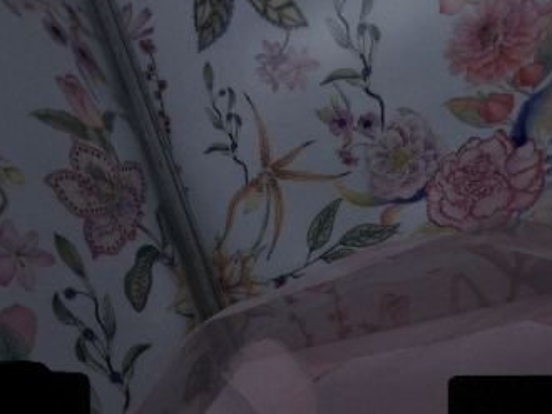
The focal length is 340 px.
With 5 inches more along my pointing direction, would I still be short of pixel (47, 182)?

Yes.

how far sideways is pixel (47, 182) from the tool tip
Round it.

Left 26 centimeters.

